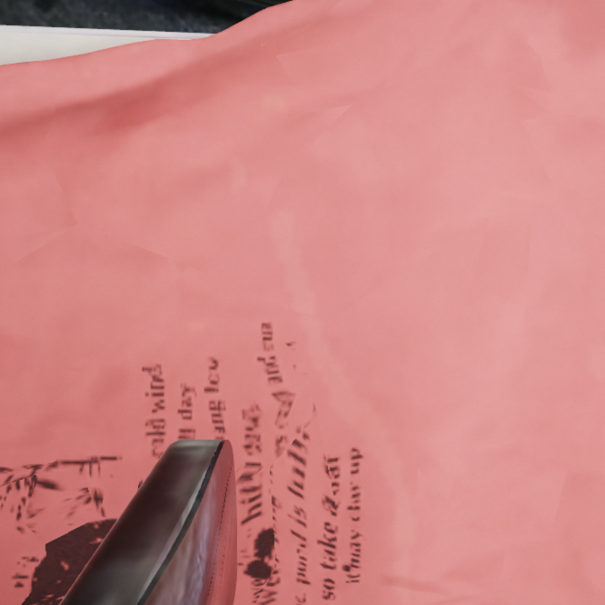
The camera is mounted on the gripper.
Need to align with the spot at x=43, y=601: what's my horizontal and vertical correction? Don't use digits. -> left: one hundred seventeen millimetres, down: one hundred four millimetres
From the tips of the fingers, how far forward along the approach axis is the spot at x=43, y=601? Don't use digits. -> one hundred eleven millimetres
